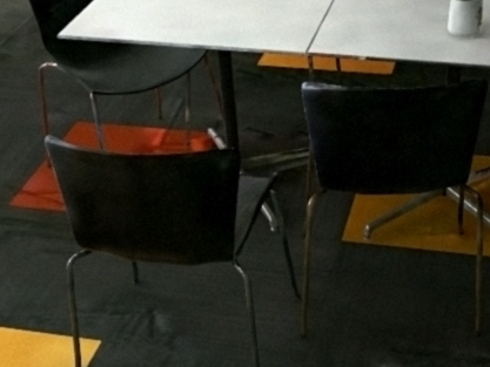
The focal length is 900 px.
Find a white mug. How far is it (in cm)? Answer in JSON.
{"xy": [469, 4], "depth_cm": 249.1}
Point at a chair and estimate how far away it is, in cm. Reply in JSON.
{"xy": [445, 128], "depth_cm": 226.8}
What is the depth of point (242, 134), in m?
3.60
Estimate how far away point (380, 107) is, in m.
2.21
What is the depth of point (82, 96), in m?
3.91
